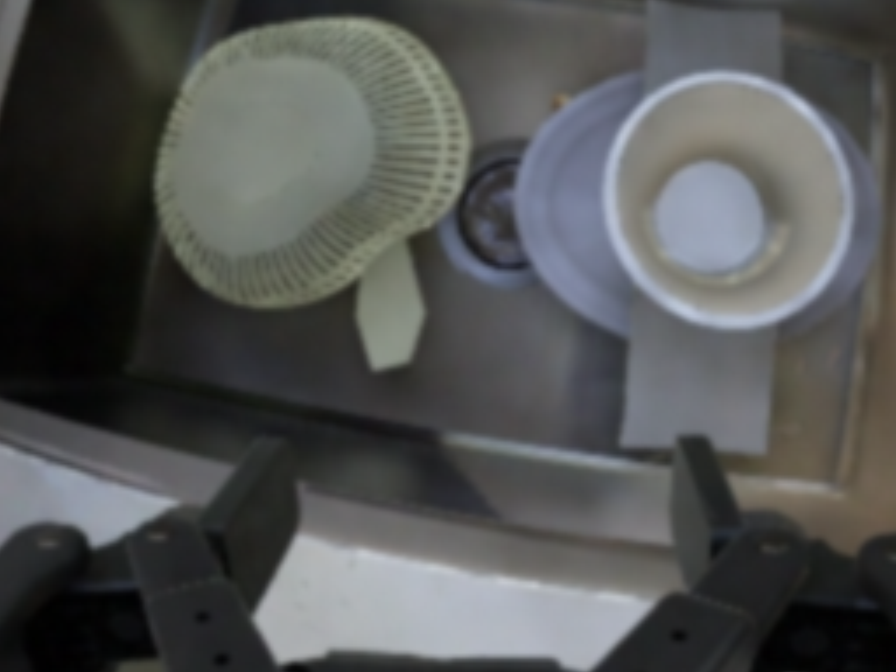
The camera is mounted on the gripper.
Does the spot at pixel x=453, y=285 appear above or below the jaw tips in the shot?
In the shot, the spot at pixel x=453, y=285 is above the jaw tips.
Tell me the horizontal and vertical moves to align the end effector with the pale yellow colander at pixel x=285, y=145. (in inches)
Roughly 5.5 in to the left and 1.6 in up.
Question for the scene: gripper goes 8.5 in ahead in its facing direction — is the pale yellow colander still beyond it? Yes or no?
yes
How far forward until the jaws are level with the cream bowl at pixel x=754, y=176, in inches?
14.6 in along the approach axis.
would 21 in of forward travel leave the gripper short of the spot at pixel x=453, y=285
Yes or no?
no
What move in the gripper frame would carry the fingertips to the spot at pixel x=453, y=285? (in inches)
Measured from the fingertips in the end effector's frame, the spot at pixel x=453, y=285 lies 2.0 in to the left, 2.7 in down and 15.6 in forward.
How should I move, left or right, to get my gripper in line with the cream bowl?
Right, as far as I can tell.
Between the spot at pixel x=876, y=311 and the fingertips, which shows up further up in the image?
In the image, the spot at pixel x=876, y=311 appears further up.
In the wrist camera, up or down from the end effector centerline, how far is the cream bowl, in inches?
Moving 0.7 in up aligns it.
